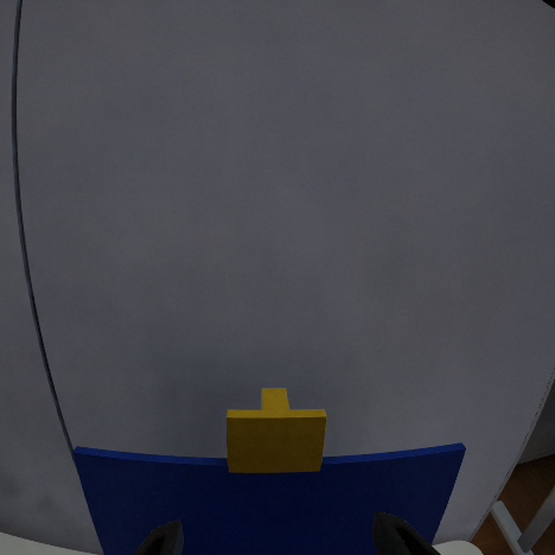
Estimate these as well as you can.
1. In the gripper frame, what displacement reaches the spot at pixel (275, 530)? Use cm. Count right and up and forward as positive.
[0.2, -3.5, 4.4]
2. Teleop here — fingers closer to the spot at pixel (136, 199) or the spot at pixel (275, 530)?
spot at pixel (275, 530)
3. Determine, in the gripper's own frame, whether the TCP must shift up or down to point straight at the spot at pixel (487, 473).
down
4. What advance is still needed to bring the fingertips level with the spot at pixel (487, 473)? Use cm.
19.2
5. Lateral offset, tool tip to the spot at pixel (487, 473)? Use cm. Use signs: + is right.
22.4
